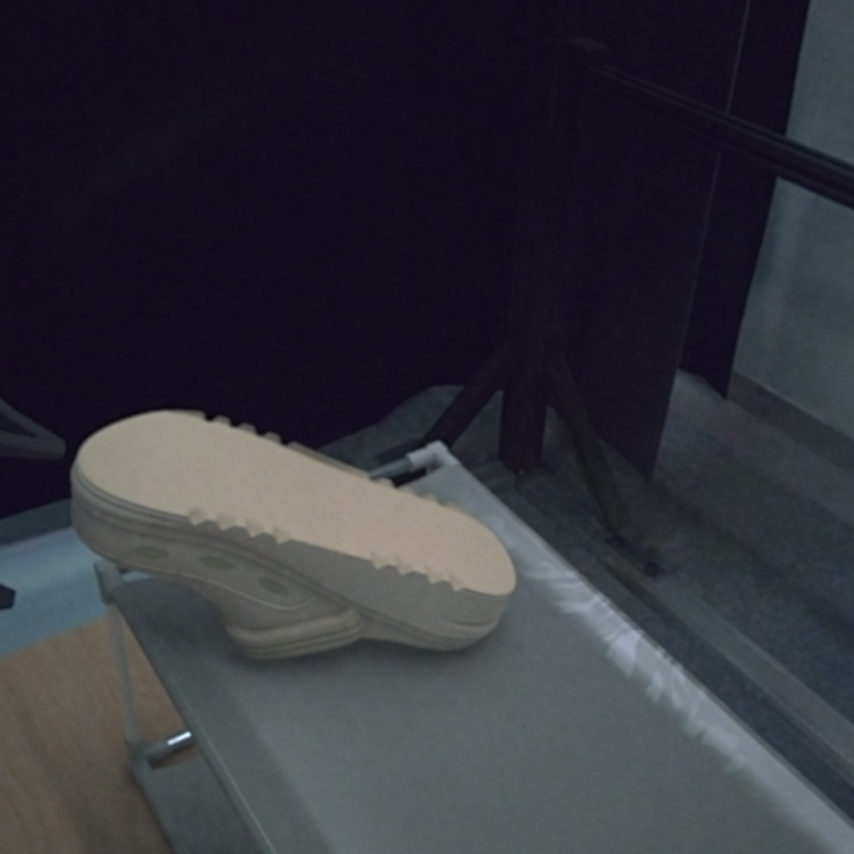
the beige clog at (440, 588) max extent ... 10 in.
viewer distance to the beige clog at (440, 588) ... 25 in.
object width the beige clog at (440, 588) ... 5 in.
